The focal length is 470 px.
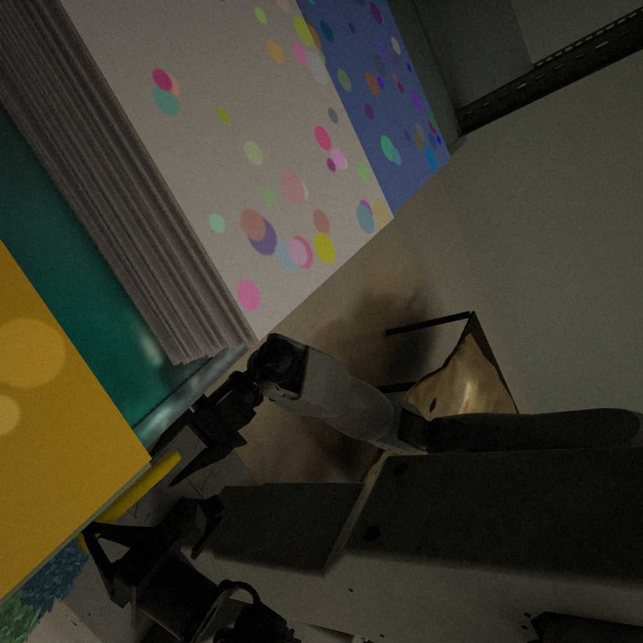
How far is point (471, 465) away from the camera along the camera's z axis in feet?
2.16

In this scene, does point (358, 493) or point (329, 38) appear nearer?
point (329, 38)

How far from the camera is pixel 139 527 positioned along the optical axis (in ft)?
1.68

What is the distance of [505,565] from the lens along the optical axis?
50.7 cm

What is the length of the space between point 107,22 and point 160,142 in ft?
0.24

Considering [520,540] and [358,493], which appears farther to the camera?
[358,493]

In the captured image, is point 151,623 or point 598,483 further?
point 151,623

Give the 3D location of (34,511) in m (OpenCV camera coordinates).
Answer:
(-0.125, 0.083, 0.205)

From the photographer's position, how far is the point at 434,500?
0.64 m

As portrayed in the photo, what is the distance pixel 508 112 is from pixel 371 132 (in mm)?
588

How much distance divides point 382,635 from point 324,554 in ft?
0.48

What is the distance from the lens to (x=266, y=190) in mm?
357

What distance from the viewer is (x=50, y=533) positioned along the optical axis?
207 mm

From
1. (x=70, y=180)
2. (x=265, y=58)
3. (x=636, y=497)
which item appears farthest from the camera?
(x=636, y=497)

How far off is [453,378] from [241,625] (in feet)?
4.89

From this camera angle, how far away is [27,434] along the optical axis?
209 mm

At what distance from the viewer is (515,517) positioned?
55.2cm

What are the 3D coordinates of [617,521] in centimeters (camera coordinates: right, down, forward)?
(30.7, 20.7, 48.8)

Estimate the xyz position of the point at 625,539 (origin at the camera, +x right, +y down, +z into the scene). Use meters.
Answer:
(0.302, 0.217, 0.468)

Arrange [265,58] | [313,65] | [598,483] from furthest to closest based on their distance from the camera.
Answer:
1. [598,483]
2. [313,65]
3. [265,58]

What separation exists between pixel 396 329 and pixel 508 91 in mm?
1546

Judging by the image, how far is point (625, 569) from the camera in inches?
17.48

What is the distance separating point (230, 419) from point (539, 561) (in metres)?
0.37
